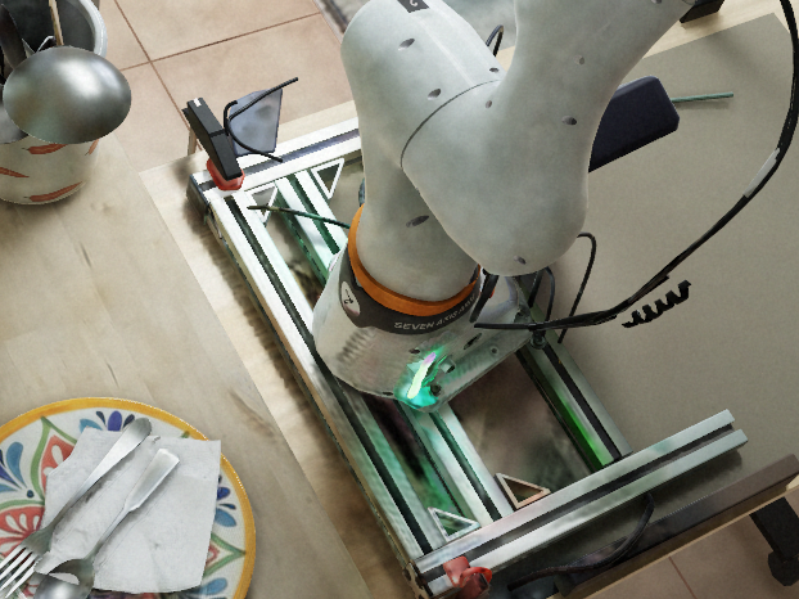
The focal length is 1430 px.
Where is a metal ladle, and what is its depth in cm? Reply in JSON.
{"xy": [79, 113], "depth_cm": 109.1}
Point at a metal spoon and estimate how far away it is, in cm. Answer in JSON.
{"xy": [52, 589], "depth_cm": 120.0}
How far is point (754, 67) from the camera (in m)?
1.732
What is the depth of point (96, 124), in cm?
109.8
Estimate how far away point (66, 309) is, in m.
1.338
